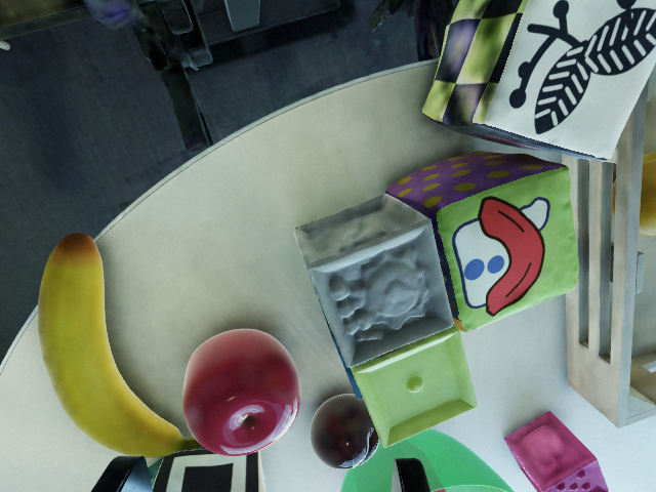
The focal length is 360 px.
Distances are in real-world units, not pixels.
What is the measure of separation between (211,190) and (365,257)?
0.129 metres

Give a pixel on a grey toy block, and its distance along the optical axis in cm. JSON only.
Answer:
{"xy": [376, 279], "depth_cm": 15.1}

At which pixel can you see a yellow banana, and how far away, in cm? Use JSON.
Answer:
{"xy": [74, 346], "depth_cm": 21.1}

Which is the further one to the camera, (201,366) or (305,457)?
(305,457)

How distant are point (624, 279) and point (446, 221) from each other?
0.164 meters

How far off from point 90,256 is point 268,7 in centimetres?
105.9

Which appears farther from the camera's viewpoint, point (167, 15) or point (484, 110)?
point (167, 15)

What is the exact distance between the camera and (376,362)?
0.163 metres

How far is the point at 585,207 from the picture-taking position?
270mm

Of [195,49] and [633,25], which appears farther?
[195,49]

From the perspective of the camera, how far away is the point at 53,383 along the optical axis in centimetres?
21.7

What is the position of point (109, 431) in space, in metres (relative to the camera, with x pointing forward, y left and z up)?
(0.234, 0.143, -0.121)

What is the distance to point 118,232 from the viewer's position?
0.229 meters

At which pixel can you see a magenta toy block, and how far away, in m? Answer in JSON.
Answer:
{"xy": [554, 447], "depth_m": 0.330}

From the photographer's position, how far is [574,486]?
0.319m

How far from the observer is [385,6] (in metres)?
0.421

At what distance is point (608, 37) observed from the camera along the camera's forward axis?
0.528 ft

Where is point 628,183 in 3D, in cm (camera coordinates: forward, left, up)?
(22.3, -18.7, 3.9)

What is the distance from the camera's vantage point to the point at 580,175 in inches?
10.23

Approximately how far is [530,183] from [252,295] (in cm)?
18.9

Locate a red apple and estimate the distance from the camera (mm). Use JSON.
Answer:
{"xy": [246, 392], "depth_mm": 206}
